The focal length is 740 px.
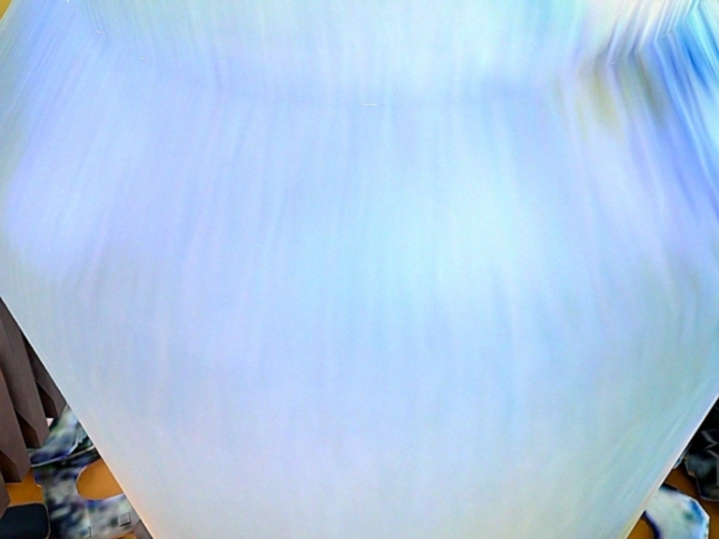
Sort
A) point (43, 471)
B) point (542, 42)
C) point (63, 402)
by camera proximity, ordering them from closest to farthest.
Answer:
point (542, 42) → point (63, 402) → point (43, 471)

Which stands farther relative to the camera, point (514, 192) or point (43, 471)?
point (43, 471)

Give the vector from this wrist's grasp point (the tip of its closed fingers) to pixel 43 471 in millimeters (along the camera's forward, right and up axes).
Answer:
(165, -104, -68)

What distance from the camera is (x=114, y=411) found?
0.04m

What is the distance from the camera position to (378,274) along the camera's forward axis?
0.03 m

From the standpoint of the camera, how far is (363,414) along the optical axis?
36mm

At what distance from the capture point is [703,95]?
3.7cm

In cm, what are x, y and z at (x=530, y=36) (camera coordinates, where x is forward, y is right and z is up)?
(3.1, 0.7, 1.0)

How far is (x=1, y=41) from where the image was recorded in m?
0.05

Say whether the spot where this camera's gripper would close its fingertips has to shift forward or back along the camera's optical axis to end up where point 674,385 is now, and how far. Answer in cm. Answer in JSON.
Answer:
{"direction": "back", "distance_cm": 3.5}

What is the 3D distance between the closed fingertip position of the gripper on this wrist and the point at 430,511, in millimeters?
37

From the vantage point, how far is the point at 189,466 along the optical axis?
0.04m

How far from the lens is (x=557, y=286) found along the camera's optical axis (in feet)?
0.11

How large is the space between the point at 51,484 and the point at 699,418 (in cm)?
23.0

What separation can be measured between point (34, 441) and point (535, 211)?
0.162ft

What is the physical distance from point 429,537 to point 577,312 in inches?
0.72

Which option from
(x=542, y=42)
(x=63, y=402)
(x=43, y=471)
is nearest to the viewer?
(x=542, y=42)

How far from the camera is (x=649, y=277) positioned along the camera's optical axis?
3.6 centimetres

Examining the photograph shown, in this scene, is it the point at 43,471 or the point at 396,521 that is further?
the point at 43,471

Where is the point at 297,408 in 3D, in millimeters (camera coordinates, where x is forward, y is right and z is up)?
(36, -3, -7)

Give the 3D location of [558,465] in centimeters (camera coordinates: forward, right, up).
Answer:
(4.0, 1.1, -1.1)

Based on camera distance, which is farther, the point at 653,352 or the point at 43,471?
the point at 43,471

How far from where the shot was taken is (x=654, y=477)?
0.05 m

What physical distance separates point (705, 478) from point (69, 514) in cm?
19.4

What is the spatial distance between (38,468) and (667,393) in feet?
0.79
